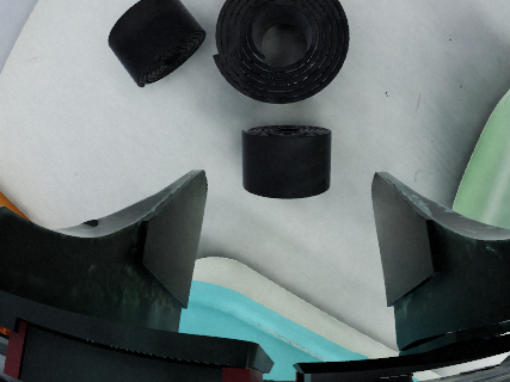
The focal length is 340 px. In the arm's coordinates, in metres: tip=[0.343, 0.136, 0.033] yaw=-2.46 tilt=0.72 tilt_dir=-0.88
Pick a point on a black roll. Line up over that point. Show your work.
Black roll: pixel (300, 166)
Going straight down, the gripper lands at: (289, 140)
Offset right in the image ≈ 0.007 m
Offset up in the image ≈ -0.017 m
Image right, in the arm's axes = (cos(yaw), sin(yaw)) = (cos(-2.46), sin(-2.46)) = (-0.777, -0.630)
Image up, in the arm's axes = (-sin(yaw), cos(yaw)) = (0.630, -0.777)
Move = offset right · image right + offset up · image up = 0.007 · (-0.777, -0.630) + (-0.017) · (0.630, -0.777) = (-0.016, 0.009) m
Goal = tip + move = (0.343, 0.136) + (-0.016, 0.009) = (0.327, 0.145) m
Length of the move = √((-0.016)² + 0.009²) = 0.018 m
Already lined up (within 0.02 m)? 0.018 < 0.02, so yes
